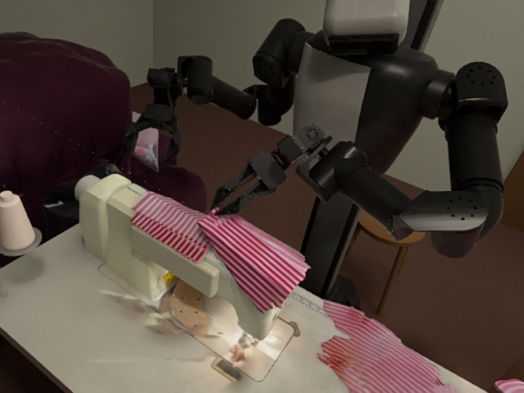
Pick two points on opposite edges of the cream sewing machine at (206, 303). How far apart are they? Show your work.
Physical span ≈ 60.9 cm
Edge pixels: (81, 194), (274, 362)
Span in pixels = √((274 - 81)² + (362 - 194)²) = 256 px
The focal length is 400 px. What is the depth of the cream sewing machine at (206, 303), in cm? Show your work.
Distance from the camera = focal length · physical span / span in pixels = 400 · 60.9 / 256 = 95.2 cm
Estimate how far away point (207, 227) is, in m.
0.839
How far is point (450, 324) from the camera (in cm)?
202.1
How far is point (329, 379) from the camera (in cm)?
89.5
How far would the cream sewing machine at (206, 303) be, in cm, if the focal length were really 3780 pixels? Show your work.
Distance from the camera = focal length · physical span / span in pixels = 3780 · 60.9 / 256 = 899.2 cm
